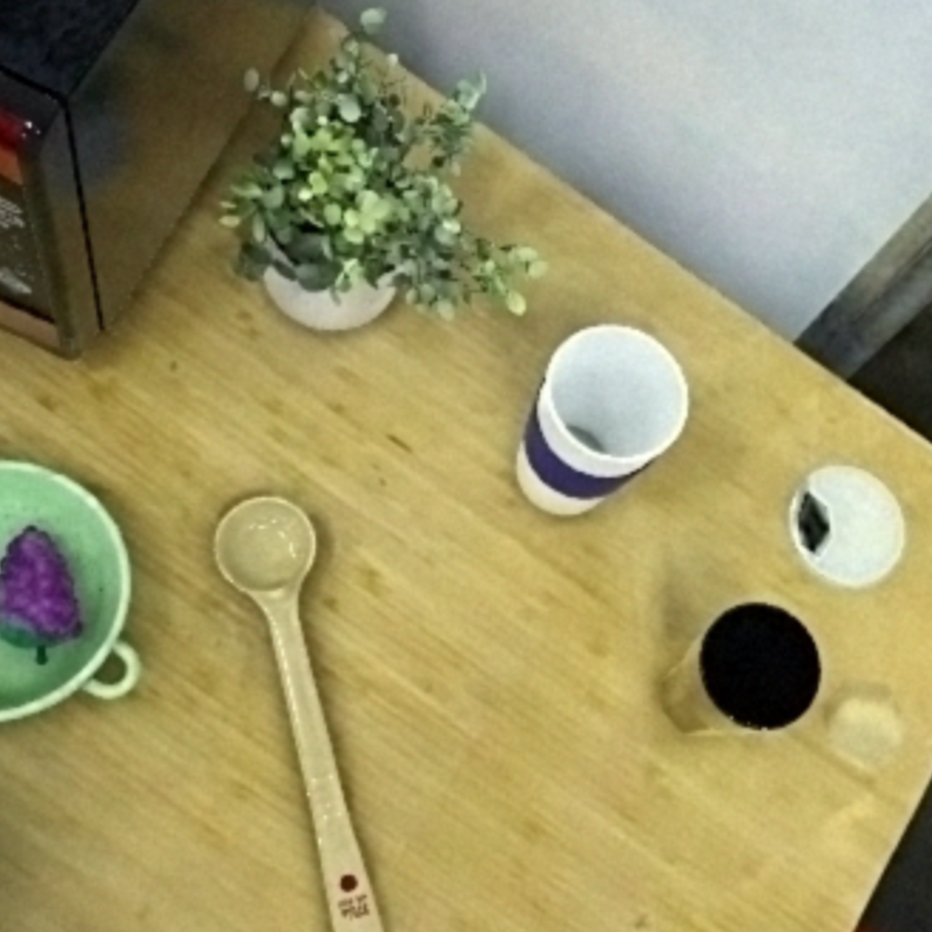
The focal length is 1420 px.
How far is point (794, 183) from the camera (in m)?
1.02
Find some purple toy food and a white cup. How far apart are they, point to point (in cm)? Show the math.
Purple toy food: pixel (26, 564), depth ≈ 85.0 cm
White cup: pixel (575, 453), depth ≈ 84.6 cm
Difference across the image ≈ 33.6 cm
Depth difference = 85.0 - 84.6 = 0.4 cm
Distance = sqrt(difference across the image^2 + depth difference^2) = sqrt(33.6^2 + 0.4^2) = 33.6 cm
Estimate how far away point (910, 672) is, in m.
1.01
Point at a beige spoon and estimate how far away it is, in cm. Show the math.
Location: (268, 549)
Edges: (250, 500), (383, 928)
Span in the image = sqrt((383 - 250)^2 + (928 - 500)^2) = 448 px
True span ≈ 28.1 cm
Distance from the camera = focal length * true span / span in the image = 1420 * 28.1 / 448 = 89.1 cm
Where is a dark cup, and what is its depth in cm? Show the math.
Location: (765, 669)
Edges: (700, 636), (788, 724)
Span in the image = sqrt((788 - 700)^2 + (724 - 636)^2) = 124 px
True span ≈ 7.7 cm
Distance from the camera = focal length * true span / span in the image = 1420 * 7.7 / 124 = 88.2 cm
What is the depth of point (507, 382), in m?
1.01
